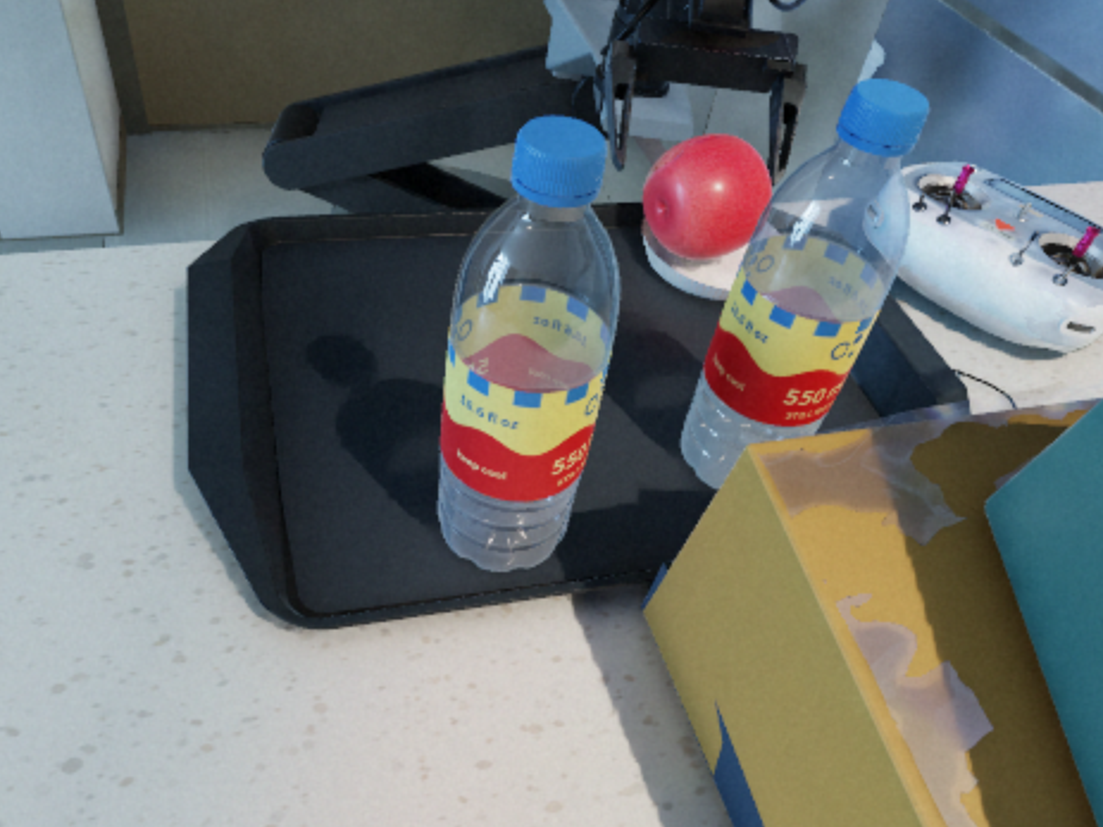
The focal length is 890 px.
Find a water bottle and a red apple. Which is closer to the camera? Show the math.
Water bottle: pixel (827, 208), depth ≈ 35.4 cm
Red apple: pixel (699, 215), depth ≈ 56.2 cm
Depths: 35.4 < 56.2
Closer: water bottle
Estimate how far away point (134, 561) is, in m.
0.410
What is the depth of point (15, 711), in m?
0.357
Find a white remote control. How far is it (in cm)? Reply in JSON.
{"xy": [1037, 299], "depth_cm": 54.8}
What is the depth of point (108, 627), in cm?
38.6
